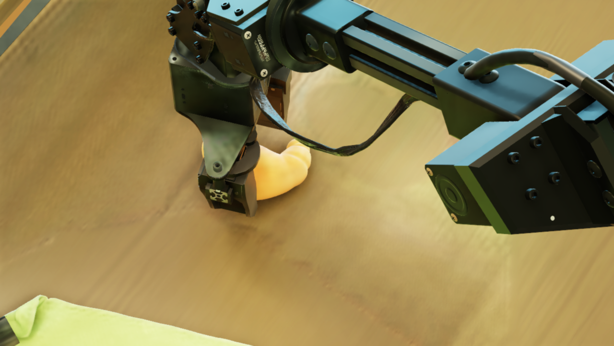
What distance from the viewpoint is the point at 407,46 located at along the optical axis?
3.061 ft

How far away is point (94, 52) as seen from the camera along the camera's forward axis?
4.119 ft

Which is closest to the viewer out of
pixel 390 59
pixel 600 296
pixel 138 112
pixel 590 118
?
pixel 590 118

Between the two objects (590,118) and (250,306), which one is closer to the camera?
(590,118)

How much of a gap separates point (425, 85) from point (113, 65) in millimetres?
374

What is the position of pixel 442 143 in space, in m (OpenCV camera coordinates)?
(0.080, -0.017, 1.214)

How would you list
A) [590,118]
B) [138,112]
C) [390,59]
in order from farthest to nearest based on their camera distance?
[138,112] > [390,59] > [590,118]

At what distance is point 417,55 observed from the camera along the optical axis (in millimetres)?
913

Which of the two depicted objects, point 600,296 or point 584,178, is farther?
point 600,296

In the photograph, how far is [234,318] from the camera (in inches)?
45.39

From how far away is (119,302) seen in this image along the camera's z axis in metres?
1.16

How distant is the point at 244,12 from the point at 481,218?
208 millimetres

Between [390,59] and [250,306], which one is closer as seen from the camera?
[390,59]

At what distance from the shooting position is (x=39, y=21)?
1.27m

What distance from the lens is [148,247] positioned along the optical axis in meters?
1.18

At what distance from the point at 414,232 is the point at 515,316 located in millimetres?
78

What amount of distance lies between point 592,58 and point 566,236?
33.1cm

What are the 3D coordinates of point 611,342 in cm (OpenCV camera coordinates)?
(16.8, 9.4, 114.0)

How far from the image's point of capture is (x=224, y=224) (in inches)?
46.72

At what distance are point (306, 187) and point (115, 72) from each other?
14.3 cm

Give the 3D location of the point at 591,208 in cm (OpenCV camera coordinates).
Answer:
(11.3, 1.4, 81.7)

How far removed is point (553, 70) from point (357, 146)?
7.42 inches

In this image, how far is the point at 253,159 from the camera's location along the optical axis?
1.13 meters
